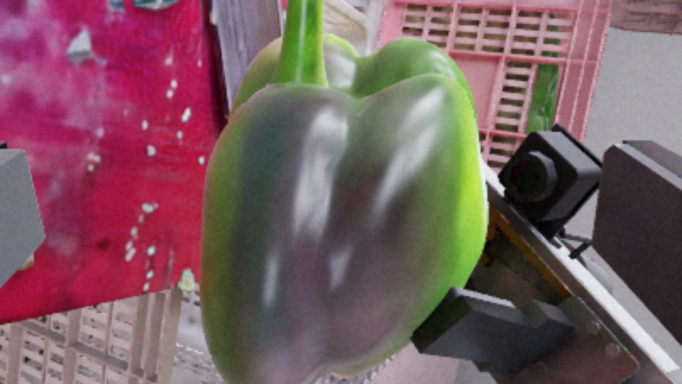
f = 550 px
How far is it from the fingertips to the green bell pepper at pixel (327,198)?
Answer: 0.6 inches
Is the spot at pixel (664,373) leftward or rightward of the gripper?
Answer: right
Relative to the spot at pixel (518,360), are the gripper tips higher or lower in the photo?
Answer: higher
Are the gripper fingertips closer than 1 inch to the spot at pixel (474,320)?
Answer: no
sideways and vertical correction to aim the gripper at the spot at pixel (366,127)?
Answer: right 0.3 inches; up 0.1 inches
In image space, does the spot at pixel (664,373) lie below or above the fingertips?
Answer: below
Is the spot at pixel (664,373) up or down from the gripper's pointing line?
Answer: down
